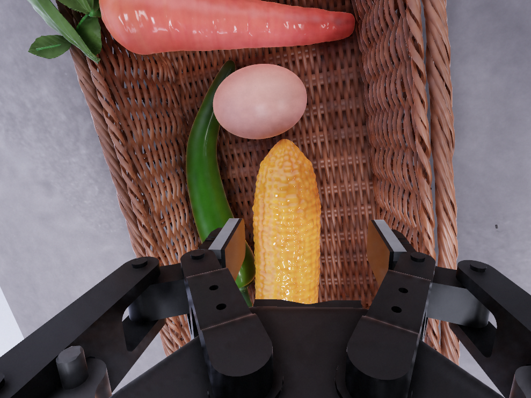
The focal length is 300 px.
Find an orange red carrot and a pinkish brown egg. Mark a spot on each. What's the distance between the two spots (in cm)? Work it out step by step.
Orange red carrot: at (157, 16), depth: about 15.3 cm
Pinkish brown egg: at (251, 88), depth: about 16.3 cm
Offset across the image: about 5.7 cm
Depth offset = 16.3 - 15.3 = 1.0 cm
Total distance = sqrt(offset across the image^2 + depth offset^2) = sqrt(5.7^2 + 1.0^2) = 5.8 cm
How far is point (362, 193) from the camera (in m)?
0.21
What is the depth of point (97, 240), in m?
0.29
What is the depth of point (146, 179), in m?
0.20
